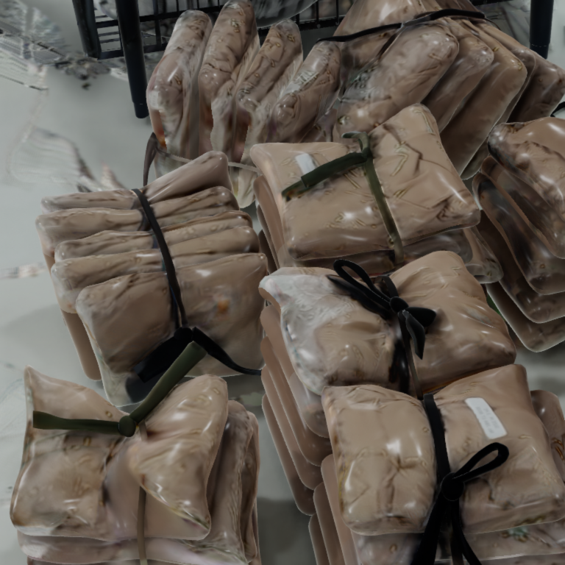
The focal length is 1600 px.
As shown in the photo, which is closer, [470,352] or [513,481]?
[513,481]

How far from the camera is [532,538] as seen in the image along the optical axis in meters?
1.07

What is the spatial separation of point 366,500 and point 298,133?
19.83 inches

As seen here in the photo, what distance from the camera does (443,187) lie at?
1.29m

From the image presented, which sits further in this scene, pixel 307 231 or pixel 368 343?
pixel 307 231

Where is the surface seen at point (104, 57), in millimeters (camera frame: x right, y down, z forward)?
(-178, -225, 1609)

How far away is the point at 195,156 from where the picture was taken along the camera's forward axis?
1.52 meters

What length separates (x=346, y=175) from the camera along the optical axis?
51.80 inches

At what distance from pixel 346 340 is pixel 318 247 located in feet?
0.46

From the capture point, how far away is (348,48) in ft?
4.93

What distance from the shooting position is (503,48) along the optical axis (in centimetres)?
146.4

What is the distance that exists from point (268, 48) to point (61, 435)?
0.50 metres

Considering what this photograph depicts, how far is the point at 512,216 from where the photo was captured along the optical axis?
134.2cm

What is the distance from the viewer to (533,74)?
1.51 meters

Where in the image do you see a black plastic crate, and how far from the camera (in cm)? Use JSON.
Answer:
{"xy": [132, 40], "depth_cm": 156.4}

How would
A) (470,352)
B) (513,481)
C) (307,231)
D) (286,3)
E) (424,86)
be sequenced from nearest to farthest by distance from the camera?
(513,481)
(470,352)
(307,231)
(424,86)
(286,3)

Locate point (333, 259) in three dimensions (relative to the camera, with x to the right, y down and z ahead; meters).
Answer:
(0.041, -0.019, 1.294)

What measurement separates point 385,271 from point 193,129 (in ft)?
0.95
